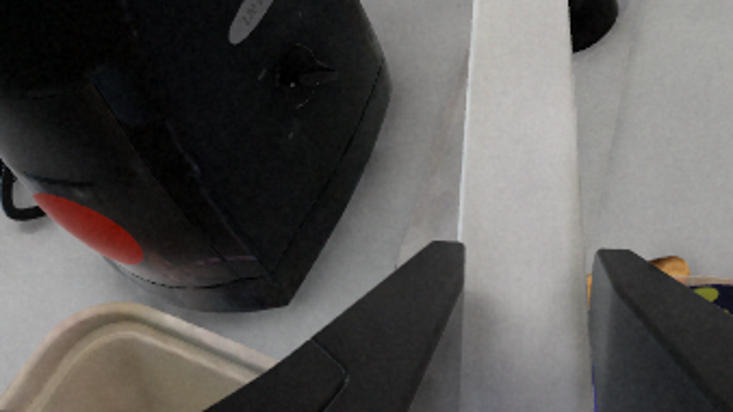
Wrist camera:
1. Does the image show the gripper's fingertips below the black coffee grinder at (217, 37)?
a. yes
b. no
a
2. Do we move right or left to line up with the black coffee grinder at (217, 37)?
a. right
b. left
b
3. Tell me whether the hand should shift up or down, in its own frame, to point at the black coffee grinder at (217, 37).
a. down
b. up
a
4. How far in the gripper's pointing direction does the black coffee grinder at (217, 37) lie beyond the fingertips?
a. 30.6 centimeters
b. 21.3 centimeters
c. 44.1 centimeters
b
